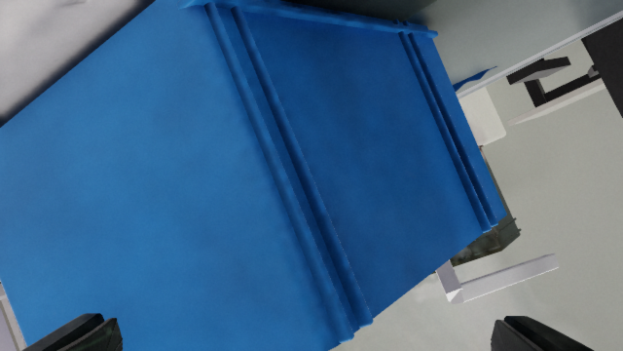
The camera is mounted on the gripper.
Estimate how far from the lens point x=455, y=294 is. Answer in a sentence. That's 870 millimetres.
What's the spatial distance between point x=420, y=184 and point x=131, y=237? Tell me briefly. ~114 millimetres
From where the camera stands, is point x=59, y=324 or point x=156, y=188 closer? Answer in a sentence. Point x=156, y=188 is the nearer one.
